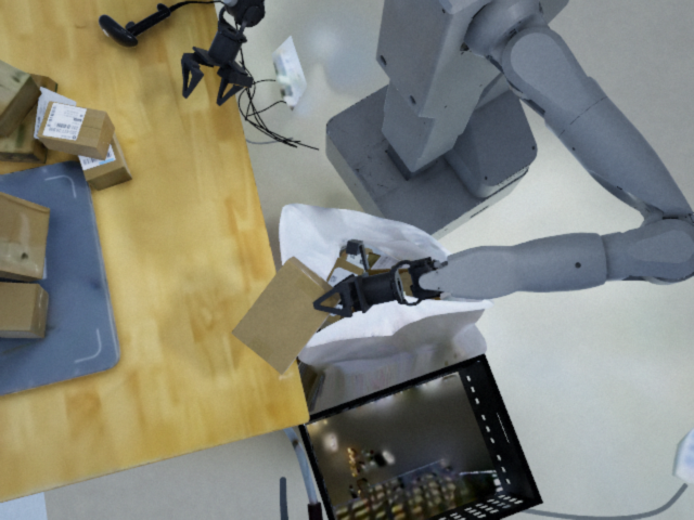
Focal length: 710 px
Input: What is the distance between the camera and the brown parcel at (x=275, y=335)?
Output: approximately 4.5 feet
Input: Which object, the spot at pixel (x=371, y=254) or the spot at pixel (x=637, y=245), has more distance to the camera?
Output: the spot at pixel (x=371, y=254)
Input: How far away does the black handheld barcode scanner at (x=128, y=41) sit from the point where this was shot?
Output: approximately 5.6 feet
